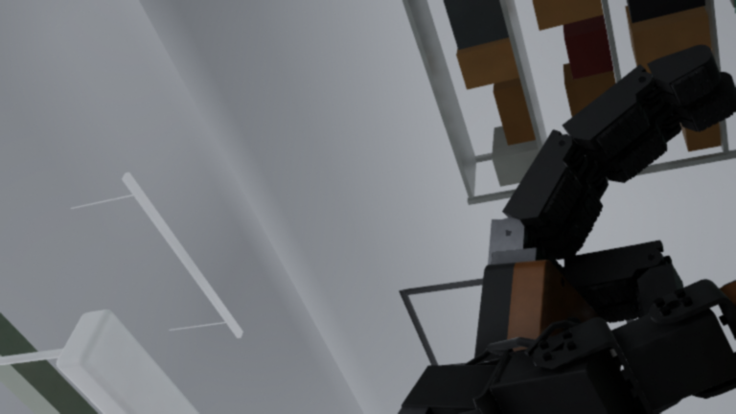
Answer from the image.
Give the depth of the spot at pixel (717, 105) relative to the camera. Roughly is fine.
Around 0.40 metres.

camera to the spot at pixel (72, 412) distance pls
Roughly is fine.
The camera is 0.91 metres from the spot at pixel (72, 412).

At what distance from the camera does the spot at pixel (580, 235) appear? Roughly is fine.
0.41 metres.

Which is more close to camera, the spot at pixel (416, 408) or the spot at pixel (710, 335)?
The spot at pixel (710, 335) is in front.

